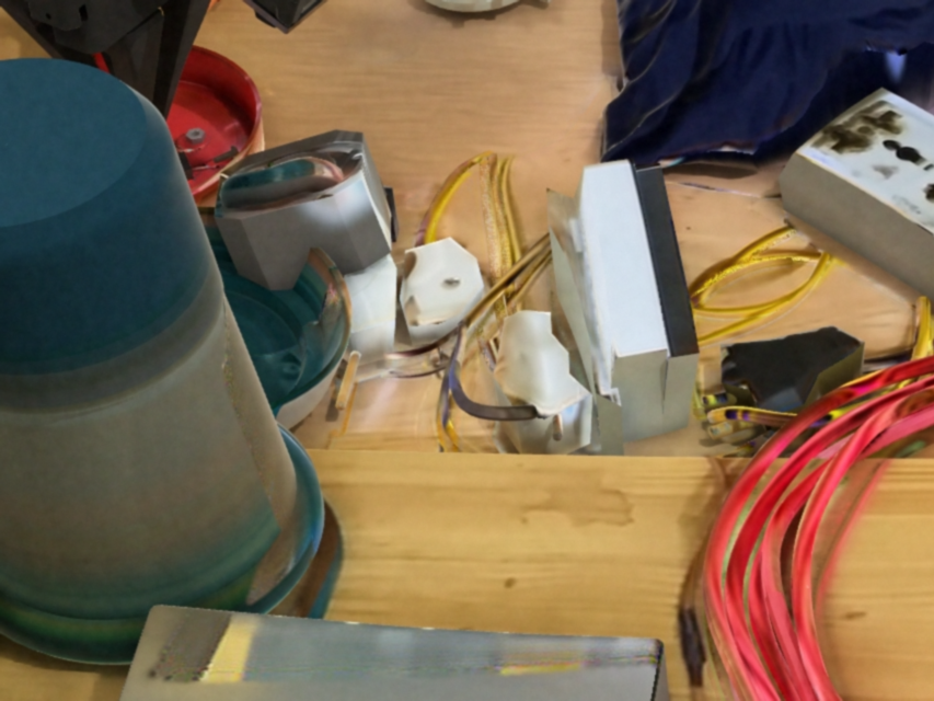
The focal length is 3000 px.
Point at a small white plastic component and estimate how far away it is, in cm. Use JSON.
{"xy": [558, 399], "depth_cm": 99.2}
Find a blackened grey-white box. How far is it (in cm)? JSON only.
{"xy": [904, 218], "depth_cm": 103.1}
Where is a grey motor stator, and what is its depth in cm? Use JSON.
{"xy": [313, 198], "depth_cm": 104.0}
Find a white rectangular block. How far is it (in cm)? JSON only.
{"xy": [637, 295], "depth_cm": 99.6}
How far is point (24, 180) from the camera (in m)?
0.811
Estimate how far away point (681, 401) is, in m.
0.993
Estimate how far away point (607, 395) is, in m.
0.979
